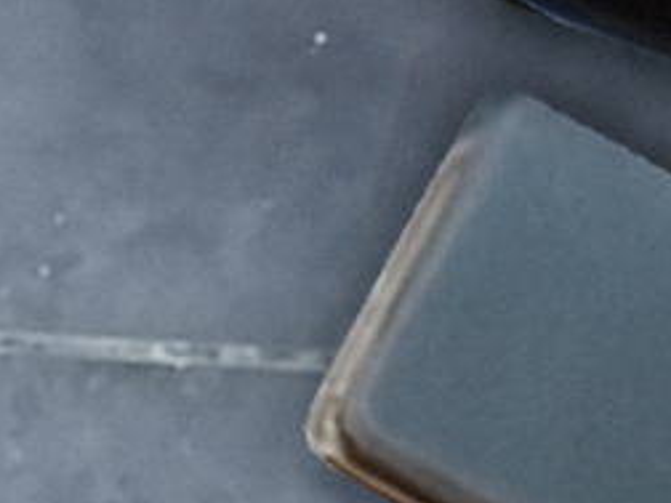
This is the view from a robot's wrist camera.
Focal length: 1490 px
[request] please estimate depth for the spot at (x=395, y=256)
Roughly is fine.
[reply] 12 inches
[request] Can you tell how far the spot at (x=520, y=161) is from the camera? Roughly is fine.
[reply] 12 inches
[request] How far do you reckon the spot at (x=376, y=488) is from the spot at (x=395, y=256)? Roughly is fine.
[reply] 2 inches
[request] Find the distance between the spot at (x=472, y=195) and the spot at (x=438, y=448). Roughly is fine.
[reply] 2 inches
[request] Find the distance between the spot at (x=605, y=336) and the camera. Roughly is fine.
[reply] 12 inches
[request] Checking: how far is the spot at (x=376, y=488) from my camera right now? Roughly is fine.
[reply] 12 inches
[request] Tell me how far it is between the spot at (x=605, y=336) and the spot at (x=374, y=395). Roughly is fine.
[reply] 2 inches
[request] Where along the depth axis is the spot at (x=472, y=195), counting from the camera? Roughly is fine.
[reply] 12 inches
